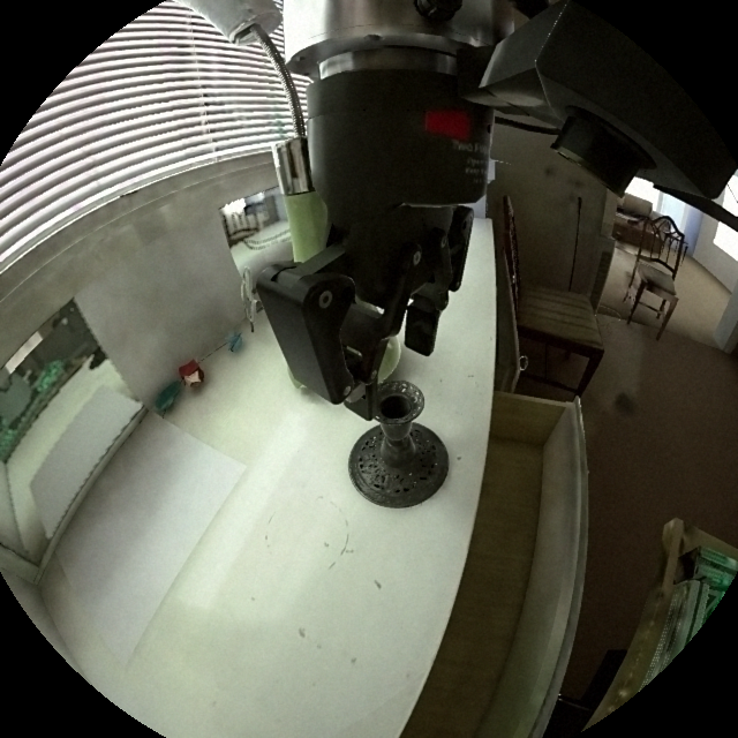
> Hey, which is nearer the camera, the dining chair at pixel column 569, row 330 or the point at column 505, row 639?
The point at column 505, row 639
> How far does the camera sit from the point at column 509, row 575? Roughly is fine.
Around 13 inches
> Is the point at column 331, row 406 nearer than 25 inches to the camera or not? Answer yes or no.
Yes
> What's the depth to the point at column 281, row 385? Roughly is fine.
Around 14 inches
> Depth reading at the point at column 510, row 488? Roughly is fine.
Around 17 inches
